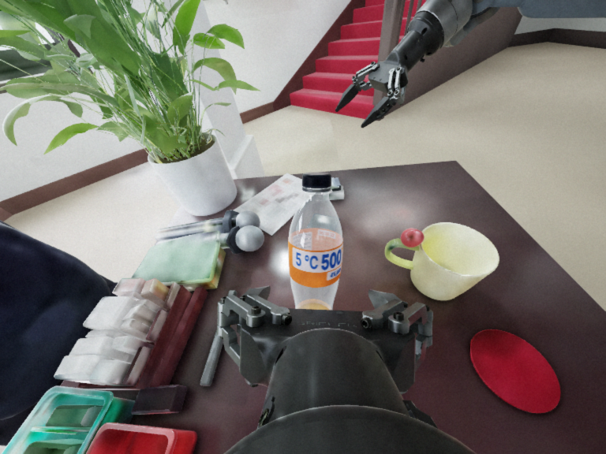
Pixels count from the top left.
In the left-right direction, how far is the red round coaster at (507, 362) from the fingers? [millimetres]
244 millimeters right
Project the fingertip-to-pale yellow cup at (458, 246) vector onto the approach axis: how long is it? [millimetres]
112 millimeters
Does reaching the white packet at (120, 290) mean moving the hand left or right?
left
left or right of the gripper, the potted plant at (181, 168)?
left
